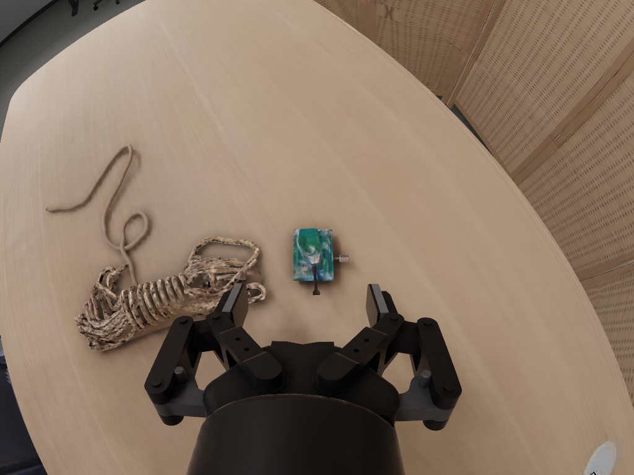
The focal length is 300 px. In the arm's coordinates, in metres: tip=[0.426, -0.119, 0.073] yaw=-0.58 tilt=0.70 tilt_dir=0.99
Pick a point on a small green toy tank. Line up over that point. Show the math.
Small green toy tank: pixel (319, 248)
Going straight down, the gripper lands at: (308, 302)
Error right in the image: about 0.009 m
Error up in the image: about 0.042 m
Image right, in the arm's axes = (cos(yaw), sin(yaw)) = (cos(-0.58), sin(-0.58)) = (0.836, -0.548)
Image up, in the arm's axes = (-sin(yaw), cos(yaw)) = (0.548, 0.836)
Move = error right * image right + error up * image up = 0.009 * (0.836, -0.548) + 0.042 * (0.548, 0.836) = (0.031, 0.030) m
New position = tip + move = (0.426, -0.119) + (0.031, 0.030) = (0.457, -0.089) m
Distance to move = sqrt(0.031^2 + 0.030^2) = 0.043 m
Already lined up (within 0.02 m)? 0.043 >= 0.02, so no
